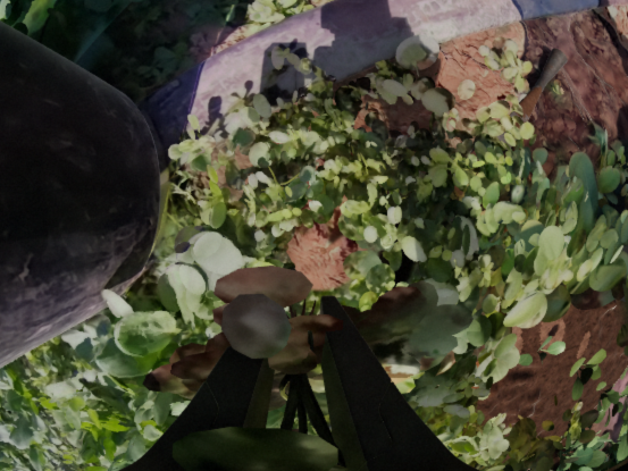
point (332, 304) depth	8.2 cm
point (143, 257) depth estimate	26.9 cm
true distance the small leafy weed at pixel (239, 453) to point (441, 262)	19.2 cm
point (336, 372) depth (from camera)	6.2 cm
